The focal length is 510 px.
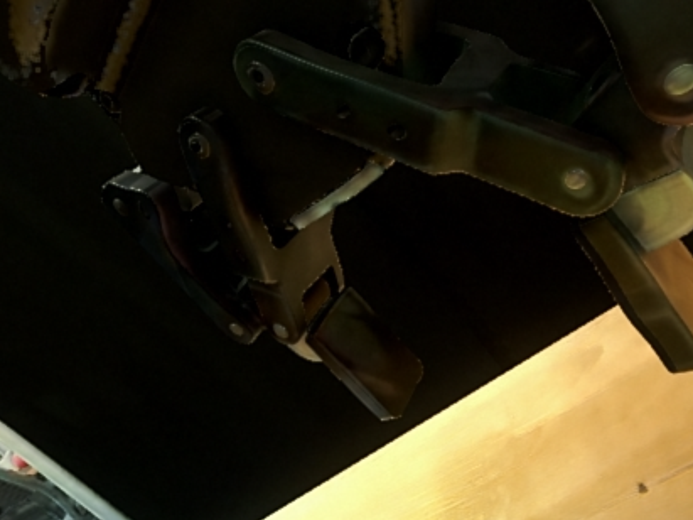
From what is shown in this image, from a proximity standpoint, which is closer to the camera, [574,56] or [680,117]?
[680,117]

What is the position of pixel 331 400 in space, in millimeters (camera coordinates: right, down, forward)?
(-21, 210, 755)

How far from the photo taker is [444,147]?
0.260ft

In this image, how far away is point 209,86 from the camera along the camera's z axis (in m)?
0.106

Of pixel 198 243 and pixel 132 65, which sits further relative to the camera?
pixel 198 243

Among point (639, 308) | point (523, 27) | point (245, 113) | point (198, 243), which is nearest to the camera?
point (639, 308)

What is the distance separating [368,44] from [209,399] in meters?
0.753

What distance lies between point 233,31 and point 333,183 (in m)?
0.032

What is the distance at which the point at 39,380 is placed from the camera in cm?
71.5

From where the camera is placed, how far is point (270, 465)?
0.812 metres

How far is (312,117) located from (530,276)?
0.636m

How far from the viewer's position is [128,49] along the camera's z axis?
0.110m

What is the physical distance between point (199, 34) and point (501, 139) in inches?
2.38

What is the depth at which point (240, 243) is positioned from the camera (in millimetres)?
122

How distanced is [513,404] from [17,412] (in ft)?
2.229

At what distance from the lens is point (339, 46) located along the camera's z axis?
0.289 feet

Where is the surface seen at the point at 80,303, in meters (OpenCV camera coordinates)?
(-0.353, 0.058, 0.705)

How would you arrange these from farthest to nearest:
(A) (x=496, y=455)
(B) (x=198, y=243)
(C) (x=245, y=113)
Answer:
1. (A) (x=496, y=455)
2. (B) (x=198, y=243)
3. (C) (x=245, y=113)

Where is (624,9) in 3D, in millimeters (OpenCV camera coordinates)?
(34, -30, 60)

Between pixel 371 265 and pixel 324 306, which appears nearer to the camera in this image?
pixel 324 306

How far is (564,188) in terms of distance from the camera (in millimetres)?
77

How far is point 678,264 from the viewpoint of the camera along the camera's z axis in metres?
0.091

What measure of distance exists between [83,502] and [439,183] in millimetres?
873
